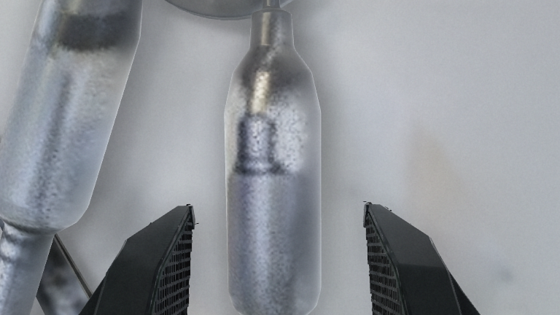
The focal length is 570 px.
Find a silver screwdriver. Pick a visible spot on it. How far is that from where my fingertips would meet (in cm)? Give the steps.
Where the fingertips would meet: pixel (271, 211), depth: about 11.3 cm
Silver screwdriver: pixel (281, 117), depth: about 10.8 cm
Forward = object depth - fingertip depth = 10.8 - 11.3 = -0.5 cm
Right of the fingertips: about 0.2 cm
Down from the fingertips: about -1.8 cm
Straight-line distance = sqrt(forward^2 + right^2 + down^2) = sqrt((-0.5)^2 + 0.2^2 + (-1.8)^2) = 1.9 cm
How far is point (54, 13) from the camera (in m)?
0.105
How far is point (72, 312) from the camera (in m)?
0.129
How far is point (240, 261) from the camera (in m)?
0.113
